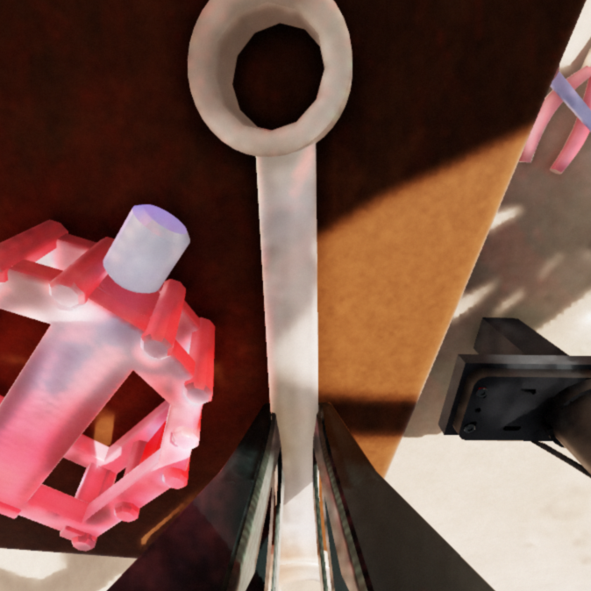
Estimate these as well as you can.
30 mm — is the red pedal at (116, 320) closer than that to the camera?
no

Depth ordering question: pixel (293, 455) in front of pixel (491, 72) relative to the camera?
no

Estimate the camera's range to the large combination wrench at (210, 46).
Measured from the camera, the large combination wrench at (210, 46) is 49 mm away.

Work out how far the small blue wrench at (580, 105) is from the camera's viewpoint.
The range from the camera to the small blue wrench at (580, 105) is 261 mm.

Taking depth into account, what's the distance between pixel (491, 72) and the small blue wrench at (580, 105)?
The Euclidean distance from pixel (491, 72) to the small blue wrench at (580, 105) measures 303 mm.

